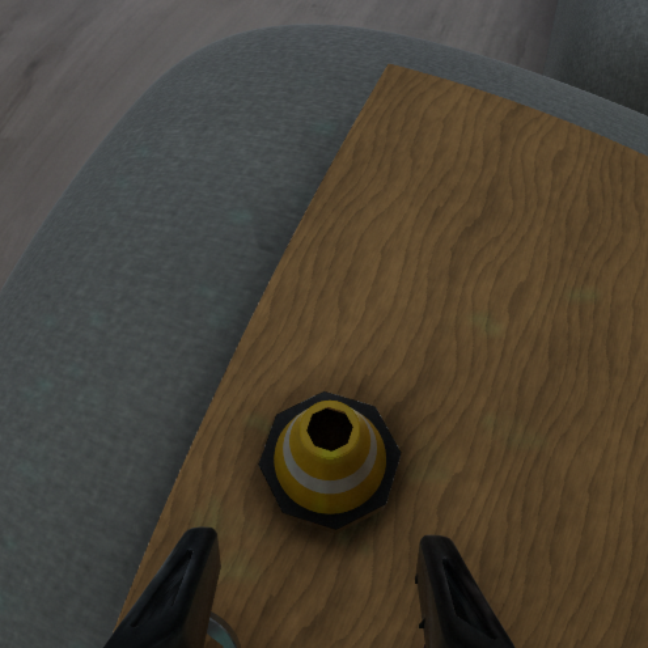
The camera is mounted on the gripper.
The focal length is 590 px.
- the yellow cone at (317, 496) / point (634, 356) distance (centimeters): 10.7
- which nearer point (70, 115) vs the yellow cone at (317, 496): yellow cone at (317, 496)
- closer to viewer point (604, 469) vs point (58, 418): point (604, 469)
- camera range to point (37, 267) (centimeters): 23.8
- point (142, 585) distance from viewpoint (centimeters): 13.6
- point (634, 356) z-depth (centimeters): 16.5
